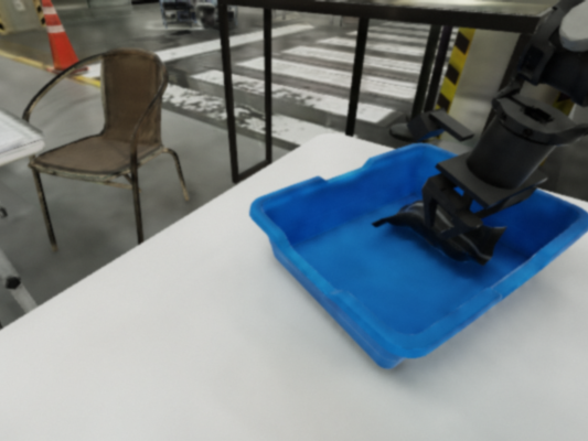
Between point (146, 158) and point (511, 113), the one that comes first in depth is point (511, 113).
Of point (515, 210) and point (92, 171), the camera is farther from point (92, 171).
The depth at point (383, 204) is 534mm.
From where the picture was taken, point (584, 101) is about 277mm away.
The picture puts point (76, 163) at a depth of 1302mm.
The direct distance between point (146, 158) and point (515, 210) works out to 1269mm.
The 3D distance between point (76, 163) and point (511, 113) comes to 1440mm.
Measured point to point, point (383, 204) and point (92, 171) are 1152mm apart.
